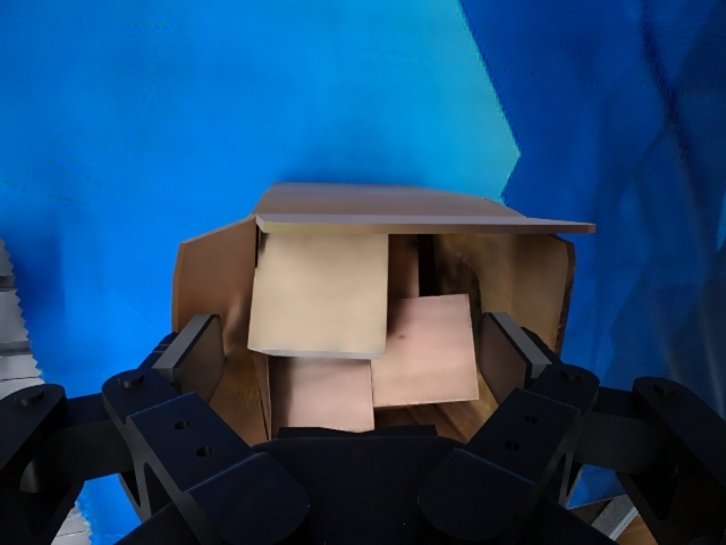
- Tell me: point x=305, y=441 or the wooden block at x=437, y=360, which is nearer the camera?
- point x=305, y=441
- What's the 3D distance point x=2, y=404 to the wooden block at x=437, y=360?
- 15.8 centimeters
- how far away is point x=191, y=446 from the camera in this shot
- 7.3 centimeters
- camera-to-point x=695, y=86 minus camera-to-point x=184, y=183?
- 9.3 centimeters
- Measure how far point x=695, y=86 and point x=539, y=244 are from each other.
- 29.8 centimeters
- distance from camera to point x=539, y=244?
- 17.6 centimeters
